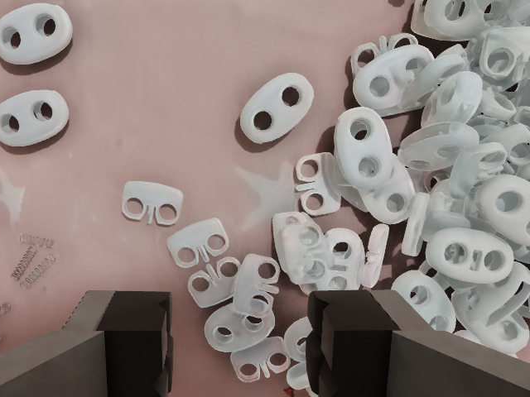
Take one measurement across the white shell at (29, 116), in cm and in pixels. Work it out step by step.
True span: about 1.4 cm
Endpoints: (21, 93), (38, 142)
Span in pixels = sqrt((38 - 21)^2 + (142 - 93)^2) = 52 px
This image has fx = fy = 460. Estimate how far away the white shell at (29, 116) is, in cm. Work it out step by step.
Distance from the camera = focal length * true span / span in pixels = 460 * 1.4 / 52 = 12.4 cm
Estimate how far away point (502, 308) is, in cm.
12.6
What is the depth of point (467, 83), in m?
0.11
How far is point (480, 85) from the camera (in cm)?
10.8
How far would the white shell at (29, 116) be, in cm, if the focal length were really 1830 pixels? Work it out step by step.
Distance from the camera = focal length * true span / span in pixels = 1830 * 1.4 / 52 = 49.3 cm
